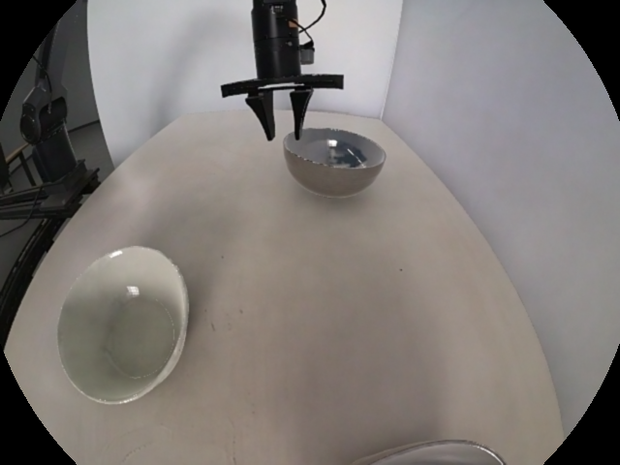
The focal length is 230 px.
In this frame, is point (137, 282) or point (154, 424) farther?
point (137, 282)

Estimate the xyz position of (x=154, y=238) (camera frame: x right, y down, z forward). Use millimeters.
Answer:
(-190, 8, 232)

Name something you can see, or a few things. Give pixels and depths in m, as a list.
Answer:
- steel bowl [332, 172]: 0.245 m
- pale green bowl [107, 313]: 0.142 m

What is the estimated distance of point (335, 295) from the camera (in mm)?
205

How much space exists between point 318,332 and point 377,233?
0.146 meters

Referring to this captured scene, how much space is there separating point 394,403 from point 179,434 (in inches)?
6.56

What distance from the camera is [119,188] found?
30.3 cm

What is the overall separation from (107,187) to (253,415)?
1.469 feet

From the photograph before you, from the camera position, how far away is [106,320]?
139 millimetres

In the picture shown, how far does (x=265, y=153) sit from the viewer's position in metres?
0.407

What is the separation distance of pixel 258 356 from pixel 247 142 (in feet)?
1.357

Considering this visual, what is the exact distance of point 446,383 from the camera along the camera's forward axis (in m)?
0.142

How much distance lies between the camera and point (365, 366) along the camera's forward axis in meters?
0.157

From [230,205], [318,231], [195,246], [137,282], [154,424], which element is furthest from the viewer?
[230,205]

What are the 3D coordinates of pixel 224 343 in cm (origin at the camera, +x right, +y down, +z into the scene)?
(-7.0, 9.1, 16.1)

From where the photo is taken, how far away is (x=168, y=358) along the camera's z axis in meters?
0.137

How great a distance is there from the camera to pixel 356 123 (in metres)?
0.614

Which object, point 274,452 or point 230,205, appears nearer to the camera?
point 274,452
